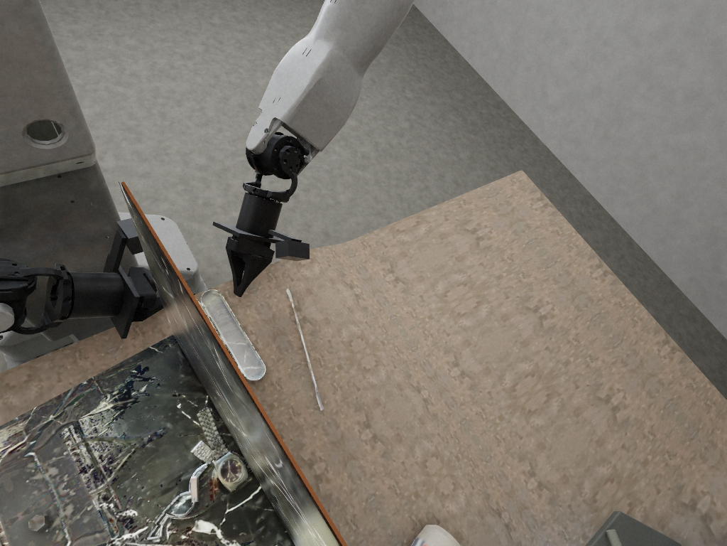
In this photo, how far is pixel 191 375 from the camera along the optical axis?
592mm

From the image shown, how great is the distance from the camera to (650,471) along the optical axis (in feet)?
2.482

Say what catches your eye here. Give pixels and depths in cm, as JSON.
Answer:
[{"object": "steel watch", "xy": [230, 472], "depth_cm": 53.7}]

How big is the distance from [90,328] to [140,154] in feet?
3.821

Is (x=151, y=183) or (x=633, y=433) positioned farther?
(x=151, y=183)

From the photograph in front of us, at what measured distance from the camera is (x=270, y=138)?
56.4 centimetres

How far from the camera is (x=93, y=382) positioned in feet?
1.819

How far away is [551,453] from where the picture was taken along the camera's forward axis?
0.722 meters

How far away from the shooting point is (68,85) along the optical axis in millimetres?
329

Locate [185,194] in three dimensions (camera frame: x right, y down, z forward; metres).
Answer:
(-0.722, -0.319, 1.662)

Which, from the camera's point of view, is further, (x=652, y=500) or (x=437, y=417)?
(x=652, y=500)

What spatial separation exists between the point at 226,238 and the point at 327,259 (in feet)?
3.228

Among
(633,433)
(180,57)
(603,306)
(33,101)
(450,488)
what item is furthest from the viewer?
(180,57)

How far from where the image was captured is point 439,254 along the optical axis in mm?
871

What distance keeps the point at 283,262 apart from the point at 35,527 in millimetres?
461

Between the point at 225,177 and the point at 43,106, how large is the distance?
1.490m

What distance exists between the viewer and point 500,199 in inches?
39.67

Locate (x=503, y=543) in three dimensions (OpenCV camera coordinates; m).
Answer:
(0.206, 0.397, 0.602)
